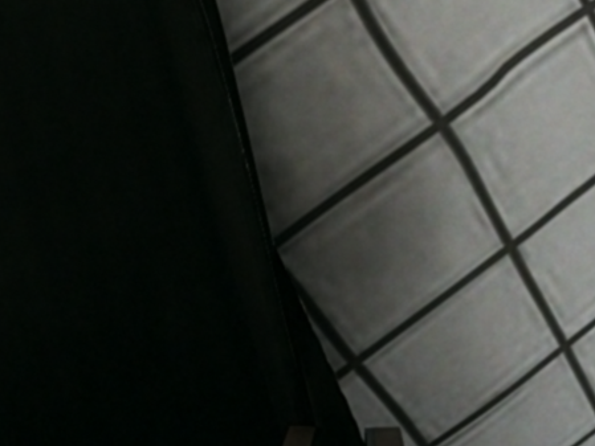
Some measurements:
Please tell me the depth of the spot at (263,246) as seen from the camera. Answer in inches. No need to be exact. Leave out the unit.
5
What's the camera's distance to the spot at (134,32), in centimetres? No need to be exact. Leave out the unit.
11
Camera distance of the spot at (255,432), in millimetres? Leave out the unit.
149
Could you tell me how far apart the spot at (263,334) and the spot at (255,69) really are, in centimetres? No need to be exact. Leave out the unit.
5
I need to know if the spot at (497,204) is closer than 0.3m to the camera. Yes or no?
yes
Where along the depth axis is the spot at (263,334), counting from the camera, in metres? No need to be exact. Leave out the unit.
0.13
